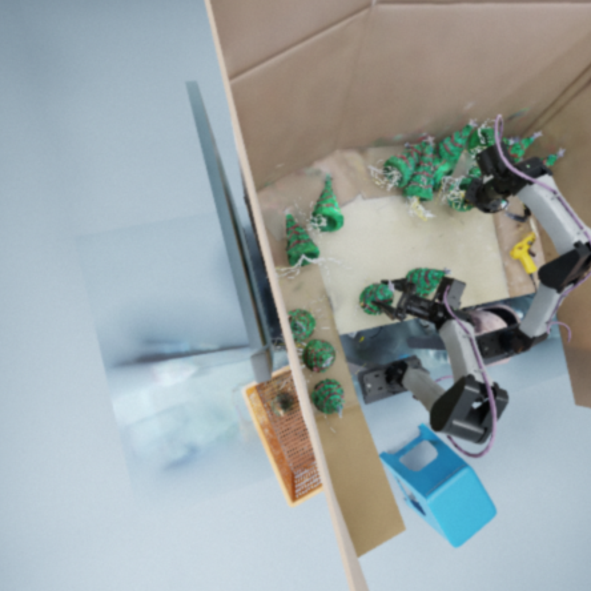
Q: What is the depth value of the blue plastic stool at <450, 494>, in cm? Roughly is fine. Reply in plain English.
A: Somewhere near 114 cm.
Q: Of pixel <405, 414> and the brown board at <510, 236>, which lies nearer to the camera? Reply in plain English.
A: The brown board at <510, 236> is closer to the camera.
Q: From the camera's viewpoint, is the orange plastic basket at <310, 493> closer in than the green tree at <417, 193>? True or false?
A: False
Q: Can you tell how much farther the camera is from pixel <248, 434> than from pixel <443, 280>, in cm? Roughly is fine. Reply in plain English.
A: It's 83 cm farther away.
